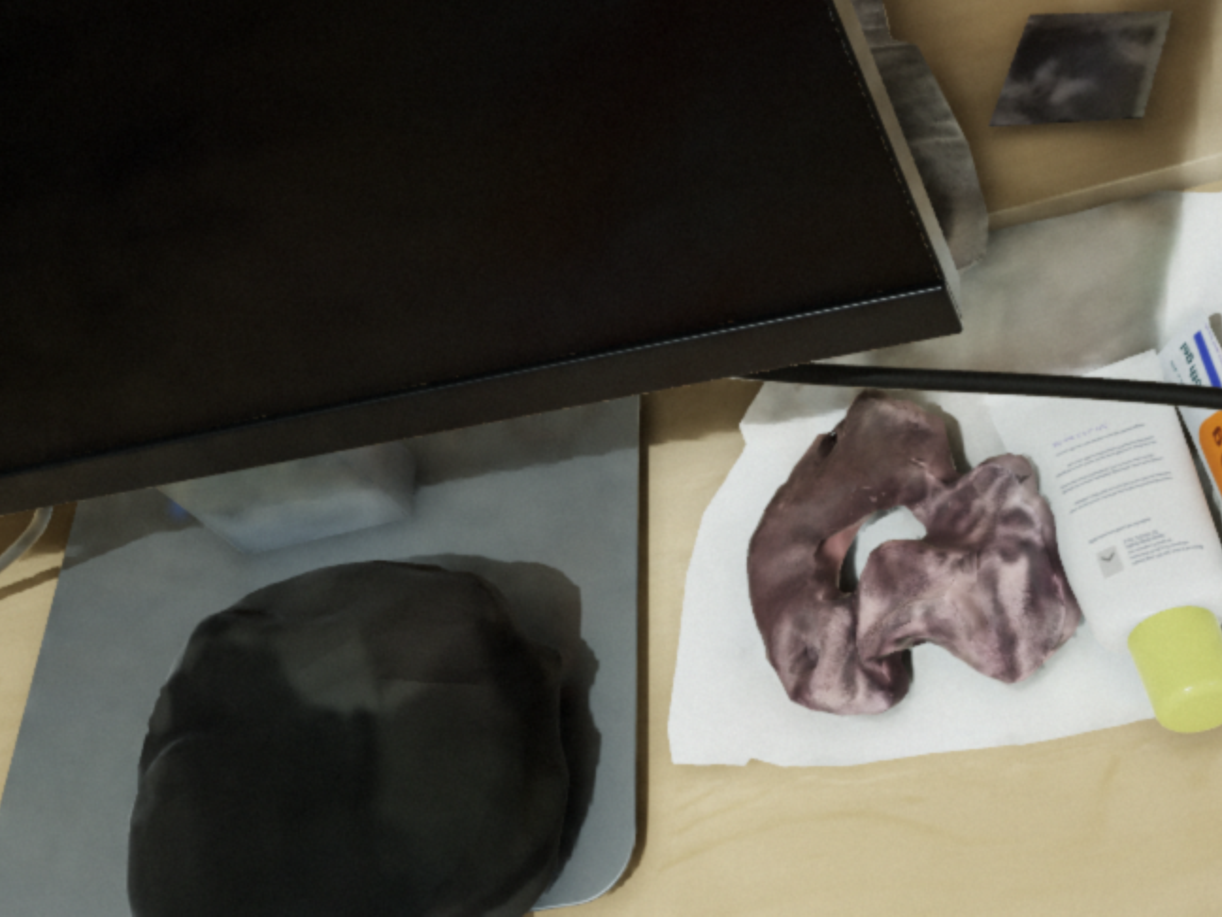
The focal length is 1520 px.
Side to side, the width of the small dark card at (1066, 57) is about 5.2 cm.
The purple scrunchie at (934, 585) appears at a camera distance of 42.6 cm.
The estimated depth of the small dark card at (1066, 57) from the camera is 53.8 cm.
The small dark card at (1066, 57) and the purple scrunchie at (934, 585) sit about 21.5 cm from each other.
